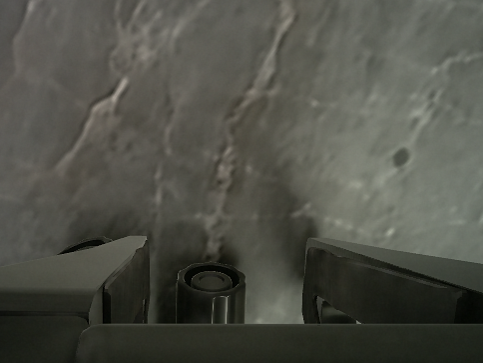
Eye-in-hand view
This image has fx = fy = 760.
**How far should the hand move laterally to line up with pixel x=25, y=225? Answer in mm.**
left 40 millimetres

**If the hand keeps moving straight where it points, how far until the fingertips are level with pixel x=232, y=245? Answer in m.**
0.007 metres

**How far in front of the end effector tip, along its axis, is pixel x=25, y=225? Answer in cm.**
1.3 centimetres

